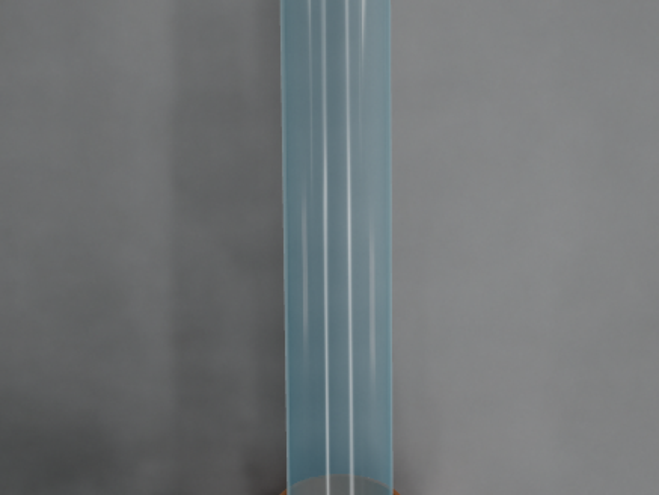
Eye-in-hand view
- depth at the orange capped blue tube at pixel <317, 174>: 0.140 metres.
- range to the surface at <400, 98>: 0.154 metres.
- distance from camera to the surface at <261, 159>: 0.155 metres.
